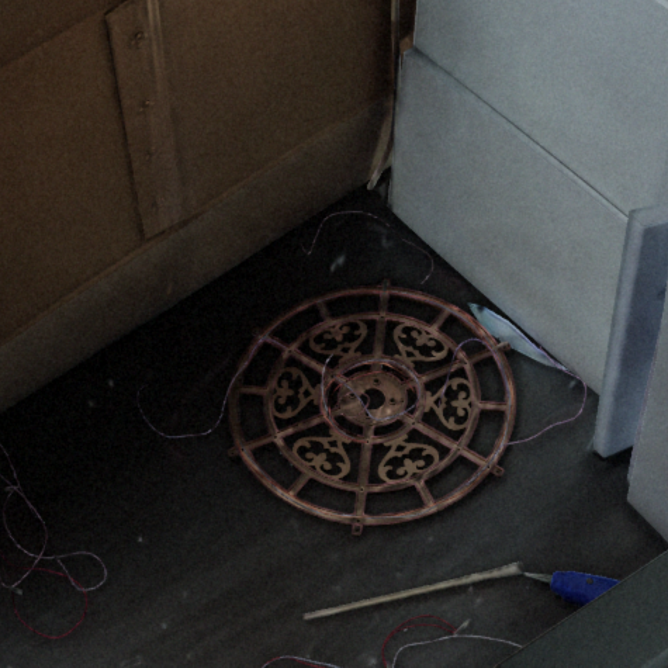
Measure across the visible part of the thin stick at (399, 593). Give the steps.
Real size ≈ 19.4 cm
Opposite edges: (301, 615), (524, 566)
Size in the image = √((524 - 301)² + (615 - 566)²) = 228 px
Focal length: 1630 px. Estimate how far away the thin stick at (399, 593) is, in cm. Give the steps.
Depth = focal length × real size / size in the image = 1630 × 19.4 / 228 = 138.7 cm
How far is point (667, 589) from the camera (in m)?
0.72
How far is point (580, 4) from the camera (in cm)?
127.2
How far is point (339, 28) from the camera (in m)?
1.41
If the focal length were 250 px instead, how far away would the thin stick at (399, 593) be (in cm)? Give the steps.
Depth = focal length × real size / size in the image = 250 × 19.4 / 228 = 21.3 cm
